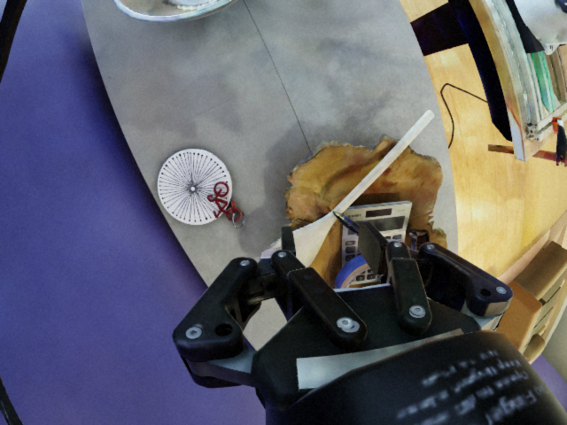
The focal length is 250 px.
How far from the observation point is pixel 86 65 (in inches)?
9.61

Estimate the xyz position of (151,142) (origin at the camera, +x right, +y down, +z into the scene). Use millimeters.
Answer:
(-175, -93, 290)

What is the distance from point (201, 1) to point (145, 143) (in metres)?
0.209

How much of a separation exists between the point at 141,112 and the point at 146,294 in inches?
9.08

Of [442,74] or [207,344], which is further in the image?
[442,74]

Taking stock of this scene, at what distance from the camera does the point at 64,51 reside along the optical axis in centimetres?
19.2

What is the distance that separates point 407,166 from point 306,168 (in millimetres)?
133

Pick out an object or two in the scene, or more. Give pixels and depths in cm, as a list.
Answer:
- wooden spoon (317, 232): 29.3 cm
- dark pen (341, 218): 27.7 cm
- white coaster (181, 174): 30.1 cm

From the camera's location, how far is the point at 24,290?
0.098 m

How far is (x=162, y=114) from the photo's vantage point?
27.9 cm

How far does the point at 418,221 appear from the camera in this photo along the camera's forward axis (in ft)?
1.058

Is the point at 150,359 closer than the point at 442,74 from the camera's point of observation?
Yes

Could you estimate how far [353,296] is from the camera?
90mm

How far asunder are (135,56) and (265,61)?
0.586 feet

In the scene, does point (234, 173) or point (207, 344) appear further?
point (234, 173)

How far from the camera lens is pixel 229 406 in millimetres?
262

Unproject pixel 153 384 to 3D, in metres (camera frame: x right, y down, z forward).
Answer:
(-0.125, 0.166, 0.175)

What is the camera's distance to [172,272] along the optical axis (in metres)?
0.316
